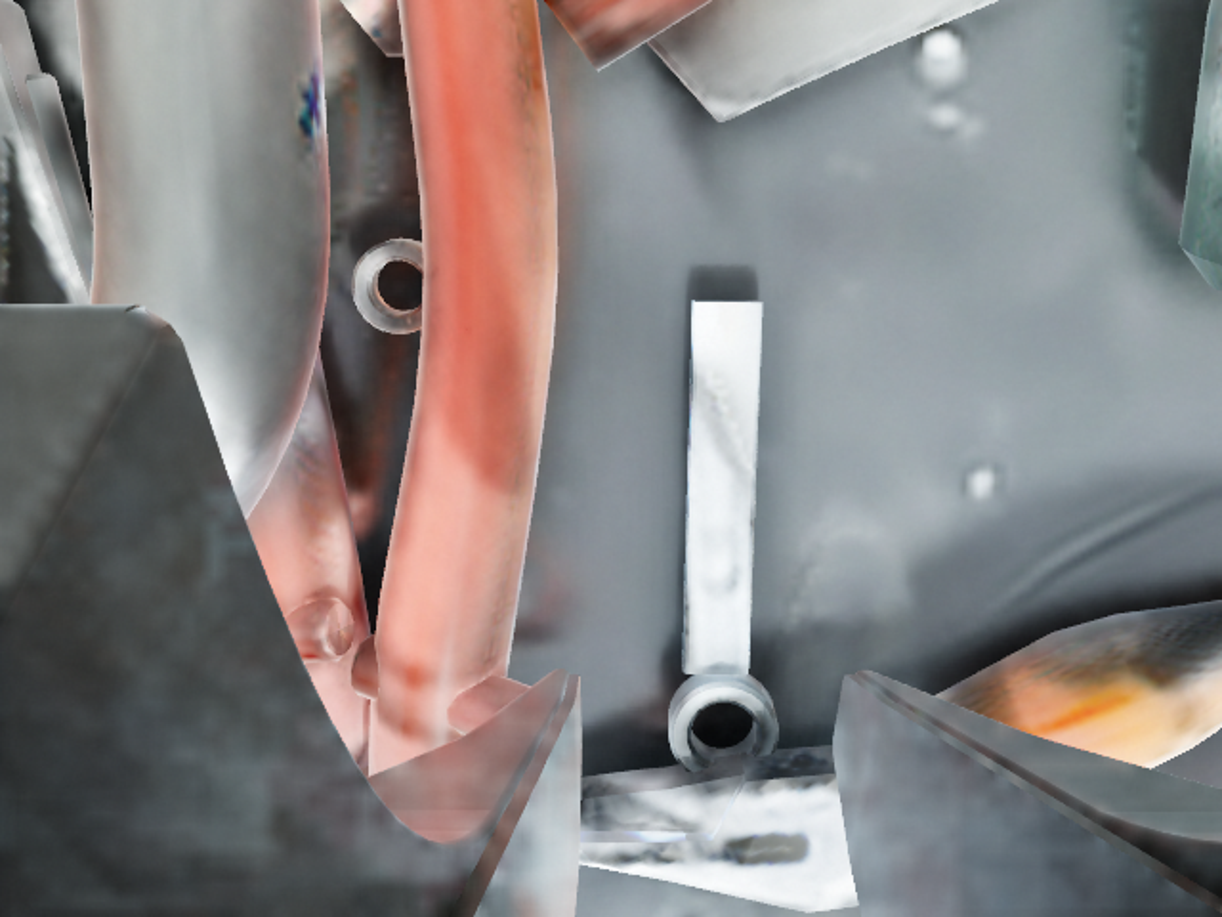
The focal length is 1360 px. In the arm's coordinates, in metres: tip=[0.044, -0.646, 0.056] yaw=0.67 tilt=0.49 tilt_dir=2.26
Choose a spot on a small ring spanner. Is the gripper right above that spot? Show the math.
Small ring spanner: pixel (713, 432)
Spot straight below the gripper: (687, 561)
Gap right in the image: about 0.003 m
Gap up in the image: about 0.018 m
Image right, in the arm's axes = (cos(yaw), sin(yaw)) = (cos(0.67), sin(0.67)) = (0.784, 0.621)
Image up, in the arm's axes = (-sin(yaw), cos(yaw)) = (-0.621, 0.784)
Move = gap right * image right + gap up * image up = 0.003 * (0.784, 0.621) + 0.018 * (-0.621, 0.784) = (-0.009, 0.016) m
Goal = tip + move = (0.044, -0.646) + (-0.009, 0.016) = (0.035, -0.630) m
Distance to move = sqrt((-0.009)^2 + 0.016^2) = 0.018 m
Lined up (within 0.02 m)? 0.018 < 0.02, so yes
